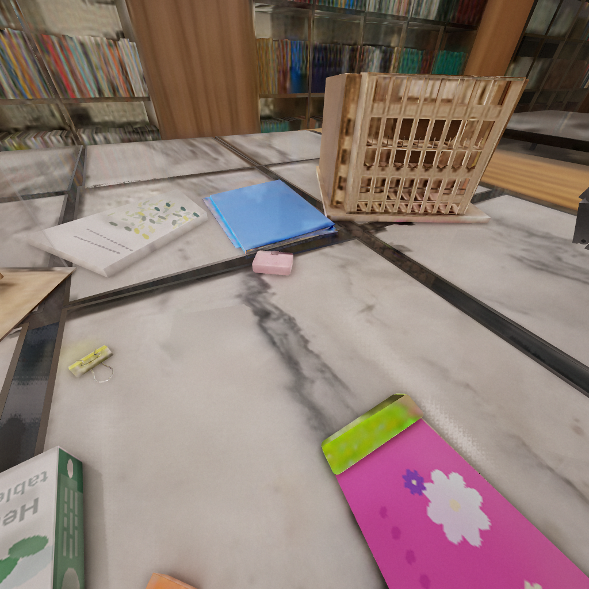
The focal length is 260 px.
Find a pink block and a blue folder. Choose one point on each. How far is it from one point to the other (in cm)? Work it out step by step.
Pink block: pixel (272, 262), depth ≈ 45.3 cm
Blue folder: pixel (244, 210), depth ≈ 63.8 cm
Offset in the image plane ≈ 17.1 cm
Depth offset = 63.8 - 45.3 = 18.5 cm
Distance = √(offset in the image plane² + depth offset²) = √(17.1² + 18.5²) = 25.2 cm
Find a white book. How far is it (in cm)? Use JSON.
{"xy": [79, 240], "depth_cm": 50.0}
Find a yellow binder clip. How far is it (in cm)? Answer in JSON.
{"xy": [79, 369], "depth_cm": 30.0}
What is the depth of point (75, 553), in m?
0.184
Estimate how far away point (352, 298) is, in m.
0.413
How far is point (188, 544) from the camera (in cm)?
19.7
